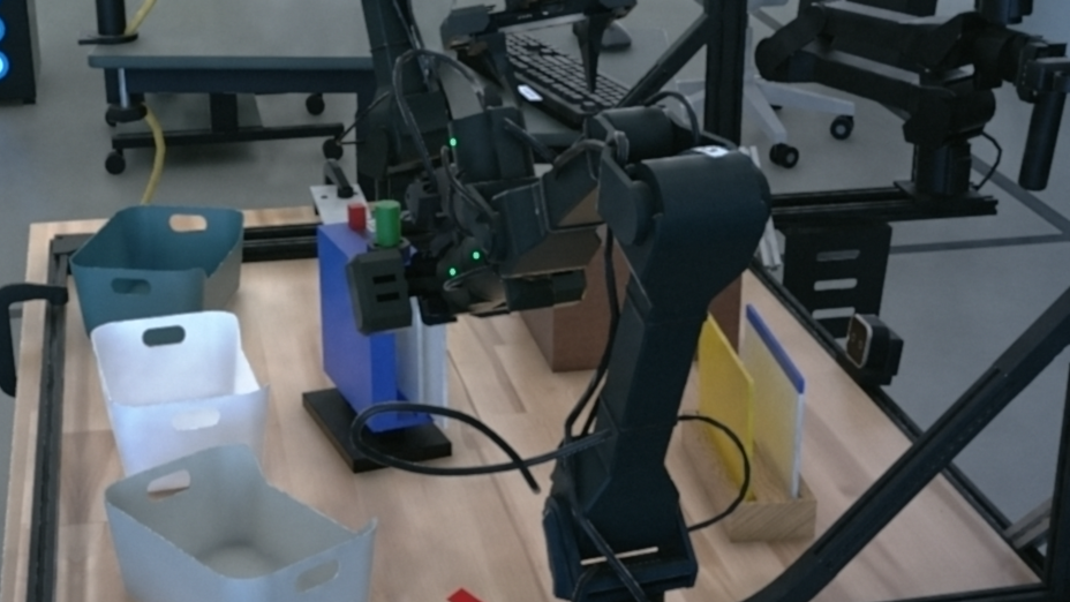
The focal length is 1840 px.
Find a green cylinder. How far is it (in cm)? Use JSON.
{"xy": [389, 222], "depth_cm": 151.8}
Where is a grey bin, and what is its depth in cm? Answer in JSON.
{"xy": [314, 582], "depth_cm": 138.3}
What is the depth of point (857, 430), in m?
1.631
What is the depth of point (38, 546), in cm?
141.7
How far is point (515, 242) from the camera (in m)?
1.236
